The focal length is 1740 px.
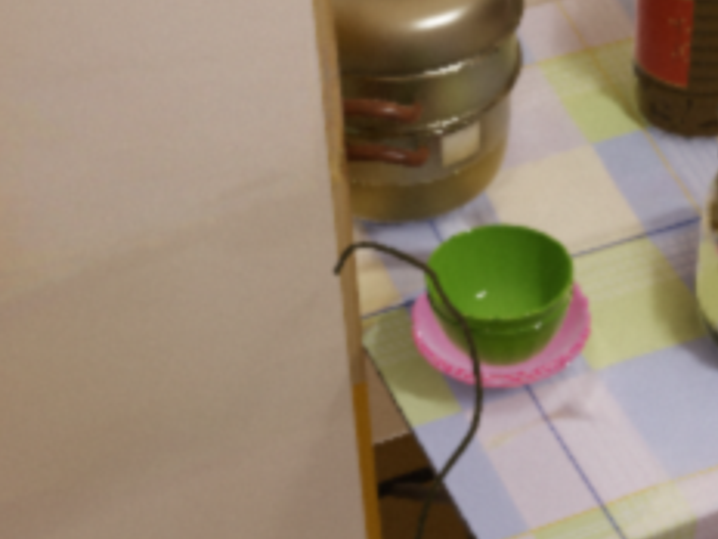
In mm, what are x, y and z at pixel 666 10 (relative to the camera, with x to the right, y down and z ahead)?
(346, -291, 1941)

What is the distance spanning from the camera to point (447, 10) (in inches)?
70.79

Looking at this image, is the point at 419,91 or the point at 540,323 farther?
the point at 419,91

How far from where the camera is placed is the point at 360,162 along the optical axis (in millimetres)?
1893

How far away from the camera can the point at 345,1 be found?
5.940 ft

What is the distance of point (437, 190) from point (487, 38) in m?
0.18

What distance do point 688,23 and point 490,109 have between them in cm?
25.8

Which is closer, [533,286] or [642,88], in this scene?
[533,286]

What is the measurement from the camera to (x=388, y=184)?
75.14 inches

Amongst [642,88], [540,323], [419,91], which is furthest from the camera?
[642,88]

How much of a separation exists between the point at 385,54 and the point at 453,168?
6.85 inches

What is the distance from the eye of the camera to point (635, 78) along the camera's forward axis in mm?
2051

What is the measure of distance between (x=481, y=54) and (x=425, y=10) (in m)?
0.08

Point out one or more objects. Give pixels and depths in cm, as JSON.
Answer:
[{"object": "steel steamer tier", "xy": [406, 100], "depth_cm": 183.0}, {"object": "green bowl", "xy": [496, 286], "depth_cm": 181.2}]

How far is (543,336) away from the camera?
5.616ft

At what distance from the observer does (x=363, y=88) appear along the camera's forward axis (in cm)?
182.5

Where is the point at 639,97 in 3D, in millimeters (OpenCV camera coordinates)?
(334, -205, 2056)

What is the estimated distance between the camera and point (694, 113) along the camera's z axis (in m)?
2.01
